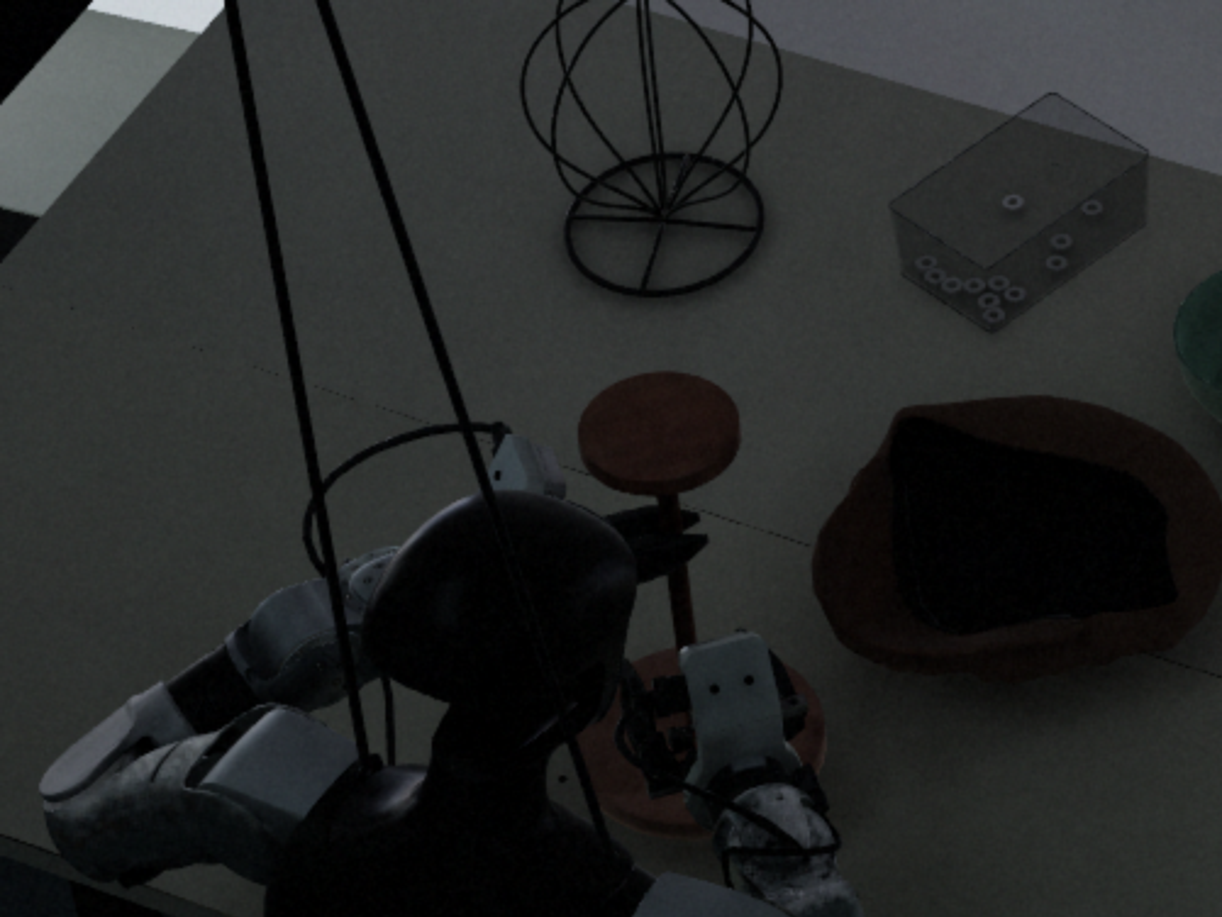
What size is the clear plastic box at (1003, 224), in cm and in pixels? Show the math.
Real size ≈ 16.3 cm
Endpoints: (917, 285), (1128, 137)
Size in pixels = sqrt((1128 - 917)^2 + (285 - 137)^2) = 258 px
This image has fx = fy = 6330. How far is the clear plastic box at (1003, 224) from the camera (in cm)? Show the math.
Depth = focal length * real size / size in pixels = 6330 * 16.3 / 258 = 399.9 cm
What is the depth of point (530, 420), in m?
3.918
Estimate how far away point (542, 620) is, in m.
3.107
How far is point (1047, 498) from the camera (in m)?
3.813
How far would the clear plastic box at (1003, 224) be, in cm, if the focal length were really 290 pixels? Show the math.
Depth = focal length * real size / size in pixels = 290 * 16.3 / 258 = 18.3 cm
